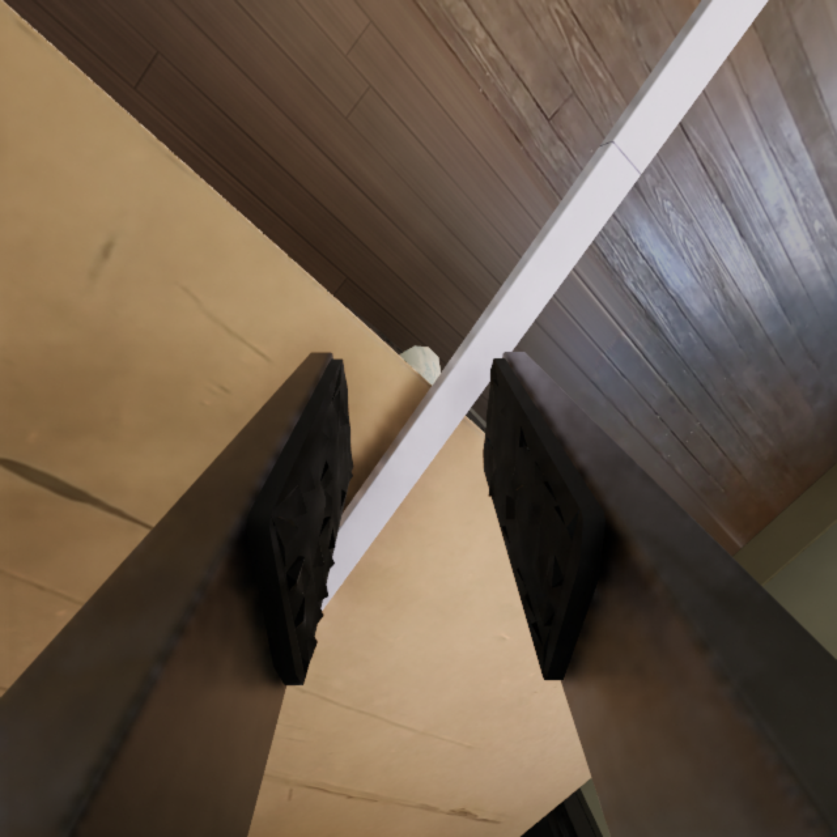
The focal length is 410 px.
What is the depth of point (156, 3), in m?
0.619
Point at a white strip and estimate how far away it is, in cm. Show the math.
Position in the image: (687, 60)
Opposite edges: (661, 57), (703, 87)
Apparent span = sqrt((703 - 661)**2 + (87 - 57)**2) = 52 px
Real span ~ 1.1 cm
Distance from the camera = focal length * real span / apparent span = 410 * 1.1 / 52 = 8.7 cm
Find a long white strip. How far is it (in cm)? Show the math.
Position in the image: (519, 309)
Opposite edges: (448, 363), (483, 388)
Apparent span = sqrt((483 - 448)**2 + (388 - 363)**2) = 43 px
Real span ~ 1.1 cm
Distance from the camera = focal length * real span / apparent span = 410 * 1.1 / 43 = 10.5 cm
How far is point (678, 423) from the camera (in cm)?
113.3
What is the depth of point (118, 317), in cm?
8.5
